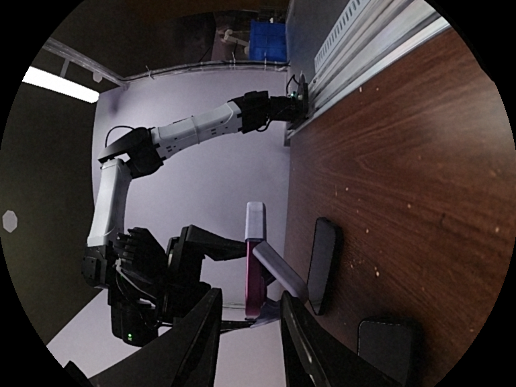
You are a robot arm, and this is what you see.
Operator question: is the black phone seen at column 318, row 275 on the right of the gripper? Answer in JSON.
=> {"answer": true}
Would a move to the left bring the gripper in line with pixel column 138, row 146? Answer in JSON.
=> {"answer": true}
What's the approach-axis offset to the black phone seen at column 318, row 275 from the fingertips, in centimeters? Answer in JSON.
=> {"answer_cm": 12.5}
